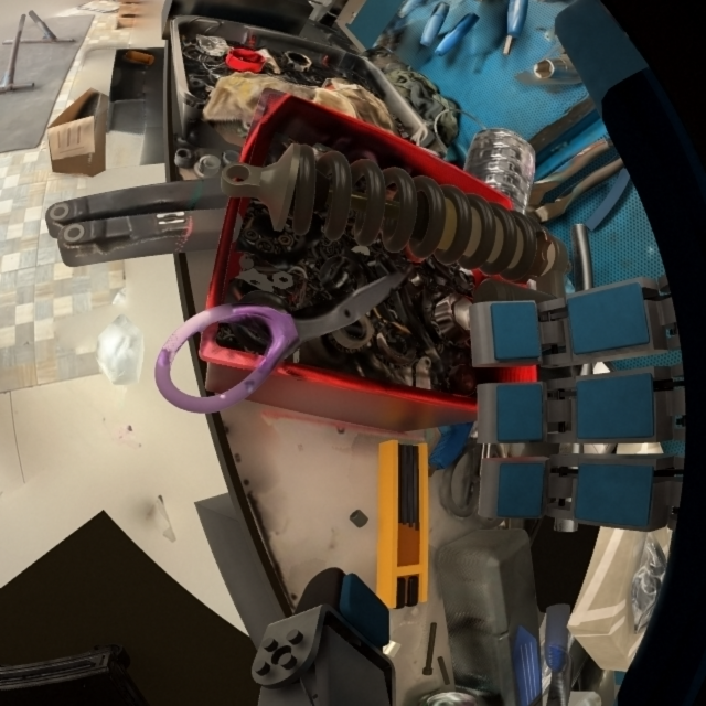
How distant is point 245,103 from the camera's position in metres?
0.282

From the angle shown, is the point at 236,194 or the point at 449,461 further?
the point at 449,461

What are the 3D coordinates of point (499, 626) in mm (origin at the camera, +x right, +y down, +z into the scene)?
(129, 241, 236)

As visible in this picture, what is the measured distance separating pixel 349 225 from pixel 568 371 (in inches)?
12.54

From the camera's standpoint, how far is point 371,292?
0.754 ft

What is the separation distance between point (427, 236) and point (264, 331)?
11.5 centimetres

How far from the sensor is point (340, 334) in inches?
8.50

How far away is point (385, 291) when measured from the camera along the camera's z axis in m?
0.239

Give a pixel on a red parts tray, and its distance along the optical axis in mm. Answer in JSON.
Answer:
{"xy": [406, 406], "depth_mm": 232}

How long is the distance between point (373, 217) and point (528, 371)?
151 mm

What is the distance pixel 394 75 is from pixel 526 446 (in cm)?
68.8

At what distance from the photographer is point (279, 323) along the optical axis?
173 mm

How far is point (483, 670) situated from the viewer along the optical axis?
22.8 cm

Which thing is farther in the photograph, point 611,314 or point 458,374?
point 458,374

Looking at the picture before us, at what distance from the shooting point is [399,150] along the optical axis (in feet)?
0.883

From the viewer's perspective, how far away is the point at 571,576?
293mm

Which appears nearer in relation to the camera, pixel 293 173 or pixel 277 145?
pixel 293 173

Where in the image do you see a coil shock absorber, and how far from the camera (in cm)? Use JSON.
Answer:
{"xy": [445, 228], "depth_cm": 21.5}

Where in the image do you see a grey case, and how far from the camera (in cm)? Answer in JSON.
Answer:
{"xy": [498, 624], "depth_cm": 23.6}

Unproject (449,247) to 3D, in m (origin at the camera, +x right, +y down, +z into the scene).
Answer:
(0.063, -0.069, 0.224)
